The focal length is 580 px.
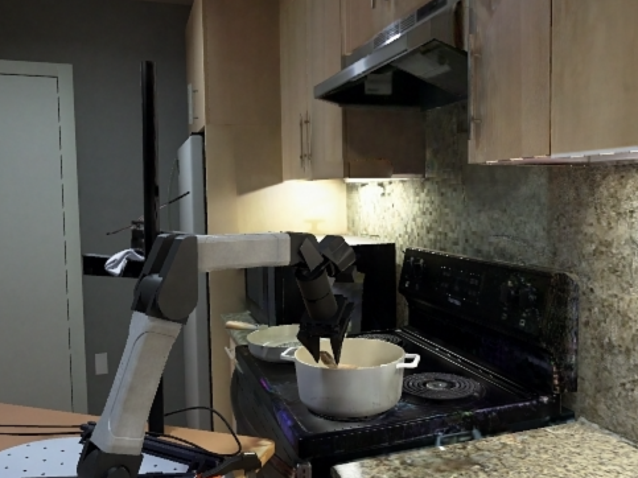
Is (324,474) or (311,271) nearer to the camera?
(311,271)

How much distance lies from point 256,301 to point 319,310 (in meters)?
1.335

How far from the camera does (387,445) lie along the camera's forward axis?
3.842 ft

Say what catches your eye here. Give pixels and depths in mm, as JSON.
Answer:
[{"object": "wall cupboard door", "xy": [496, 48], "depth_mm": 1067}, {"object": "white pot", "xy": [381, 369], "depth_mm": 1185}, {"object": "frying pan", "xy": [279, 336], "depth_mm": 1840}]

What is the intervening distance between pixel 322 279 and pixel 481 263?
2.117 ft

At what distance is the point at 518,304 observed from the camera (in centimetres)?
132.2

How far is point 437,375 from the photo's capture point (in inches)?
57.17

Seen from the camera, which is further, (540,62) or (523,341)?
(523,341)

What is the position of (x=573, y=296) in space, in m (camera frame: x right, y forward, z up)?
(0.580, 1.288, -0.131)

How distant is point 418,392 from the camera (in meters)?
1.327

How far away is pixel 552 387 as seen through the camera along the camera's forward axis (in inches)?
50.98

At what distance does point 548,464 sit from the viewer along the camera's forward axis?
1.108m

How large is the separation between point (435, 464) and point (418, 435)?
7.5 centimetres

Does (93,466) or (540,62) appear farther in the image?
(540,62)

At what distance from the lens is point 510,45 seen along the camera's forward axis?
1024 millimetres

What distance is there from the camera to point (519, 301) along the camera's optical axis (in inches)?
51.95

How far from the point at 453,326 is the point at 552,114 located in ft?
2.989

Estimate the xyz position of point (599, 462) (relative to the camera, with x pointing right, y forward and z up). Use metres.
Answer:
(0.547, 1.105, -0.438)
